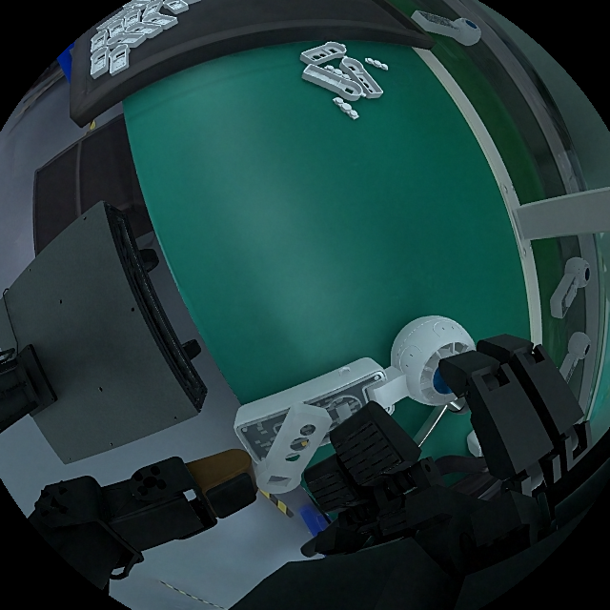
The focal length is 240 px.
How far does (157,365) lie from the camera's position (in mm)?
432

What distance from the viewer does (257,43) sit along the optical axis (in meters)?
0.12

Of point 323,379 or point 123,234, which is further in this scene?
point 123,234

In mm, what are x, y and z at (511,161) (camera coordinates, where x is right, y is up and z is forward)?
(313, 218, 224)

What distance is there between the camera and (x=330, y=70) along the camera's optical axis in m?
0.14

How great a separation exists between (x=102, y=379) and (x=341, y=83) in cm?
67.0

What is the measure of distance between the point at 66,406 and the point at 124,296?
38.1 centimetres

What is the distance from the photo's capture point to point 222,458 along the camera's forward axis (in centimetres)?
8.7

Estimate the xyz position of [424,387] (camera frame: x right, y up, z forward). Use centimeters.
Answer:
(7.3, -5.0, 12.9)

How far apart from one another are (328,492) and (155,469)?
74 mm

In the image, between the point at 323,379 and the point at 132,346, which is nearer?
the point at 323,379

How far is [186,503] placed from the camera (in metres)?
0.06

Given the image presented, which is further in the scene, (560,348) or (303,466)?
(560,348)

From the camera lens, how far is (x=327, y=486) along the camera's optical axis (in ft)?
0.28

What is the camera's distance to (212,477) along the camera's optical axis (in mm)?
76

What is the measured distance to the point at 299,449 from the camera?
13.8cm

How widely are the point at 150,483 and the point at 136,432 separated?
55.0 cm
